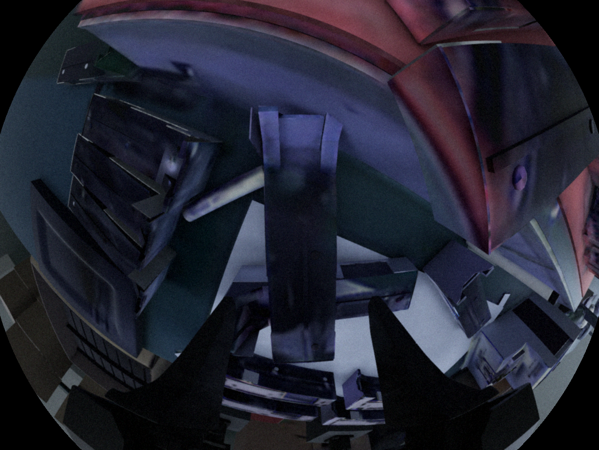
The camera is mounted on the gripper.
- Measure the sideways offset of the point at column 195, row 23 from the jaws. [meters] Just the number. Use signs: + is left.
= 0.037
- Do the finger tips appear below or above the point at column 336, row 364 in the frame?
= above
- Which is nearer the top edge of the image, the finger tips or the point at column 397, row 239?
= the point at column 397, row 239
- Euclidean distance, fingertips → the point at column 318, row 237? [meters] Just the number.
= 0.042
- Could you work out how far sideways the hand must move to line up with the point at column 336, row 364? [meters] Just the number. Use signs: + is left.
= -0.047
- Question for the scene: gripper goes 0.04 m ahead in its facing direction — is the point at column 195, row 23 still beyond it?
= no
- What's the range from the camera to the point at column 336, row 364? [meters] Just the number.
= 0.239
